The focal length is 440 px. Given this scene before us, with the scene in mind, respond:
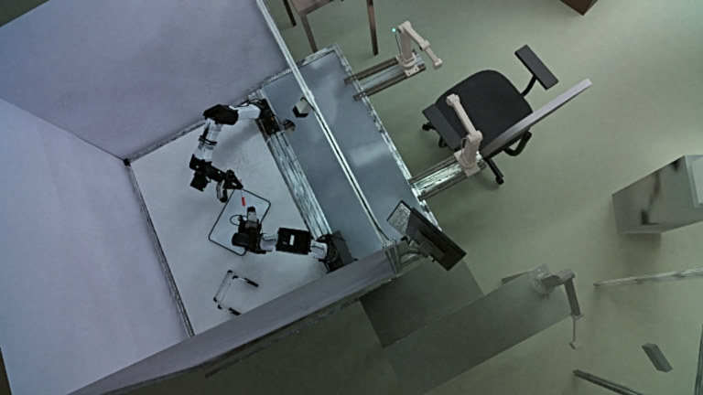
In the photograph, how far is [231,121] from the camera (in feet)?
6.26

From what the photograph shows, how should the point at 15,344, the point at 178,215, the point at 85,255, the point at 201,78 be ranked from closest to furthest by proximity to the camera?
the point at 15,344 → the point at 85,255 → the point at 201,78 → the point at 178,215

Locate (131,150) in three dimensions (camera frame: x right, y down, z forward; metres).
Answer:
(-1.160, -0.248, 2.326)

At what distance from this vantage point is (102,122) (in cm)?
203.6

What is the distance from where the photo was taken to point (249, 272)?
2127 millimetres

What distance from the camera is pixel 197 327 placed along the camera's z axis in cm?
209.3

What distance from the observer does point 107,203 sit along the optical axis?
201.9cm

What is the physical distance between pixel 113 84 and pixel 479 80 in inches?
73.27

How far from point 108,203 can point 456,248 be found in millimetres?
1619

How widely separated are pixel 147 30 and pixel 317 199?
39.83 inches

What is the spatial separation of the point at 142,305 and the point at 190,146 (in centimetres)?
85.4

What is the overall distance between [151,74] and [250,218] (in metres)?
0.76

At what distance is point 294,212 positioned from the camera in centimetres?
217.3

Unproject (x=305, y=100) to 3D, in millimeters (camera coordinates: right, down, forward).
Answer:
(-157, -331, 1499)

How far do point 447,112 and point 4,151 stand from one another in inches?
79.47

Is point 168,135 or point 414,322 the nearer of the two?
point 414,322

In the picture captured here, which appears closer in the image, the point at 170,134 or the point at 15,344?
the point at 15,344

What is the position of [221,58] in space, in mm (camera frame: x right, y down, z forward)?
(-605, -643, 2046)

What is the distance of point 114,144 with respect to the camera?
7.280 ft

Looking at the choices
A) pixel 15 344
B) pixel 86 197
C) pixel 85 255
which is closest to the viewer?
pixel 15 344

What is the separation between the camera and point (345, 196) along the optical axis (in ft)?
7.05

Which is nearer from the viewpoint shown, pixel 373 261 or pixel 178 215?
pixel 373 261

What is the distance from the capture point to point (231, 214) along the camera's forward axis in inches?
86.76
